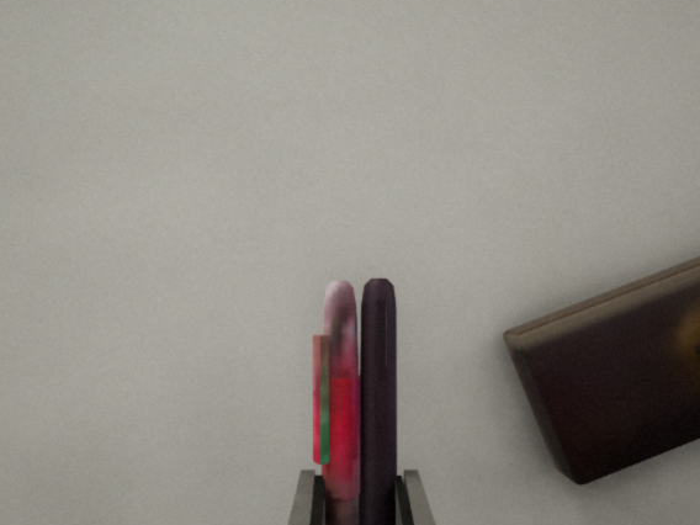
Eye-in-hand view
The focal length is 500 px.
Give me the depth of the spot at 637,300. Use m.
0.185 m.
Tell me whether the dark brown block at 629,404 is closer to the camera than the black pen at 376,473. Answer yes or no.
No.
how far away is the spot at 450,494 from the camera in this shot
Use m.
0.198 m.
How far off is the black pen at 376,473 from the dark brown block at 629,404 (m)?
0.102 m.
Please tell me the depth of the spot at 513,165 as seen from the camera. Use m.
0.211 m.
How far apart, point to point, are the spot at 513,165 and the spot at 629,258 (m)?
0.061 m.
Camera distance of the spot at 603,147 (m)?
0.212 m.
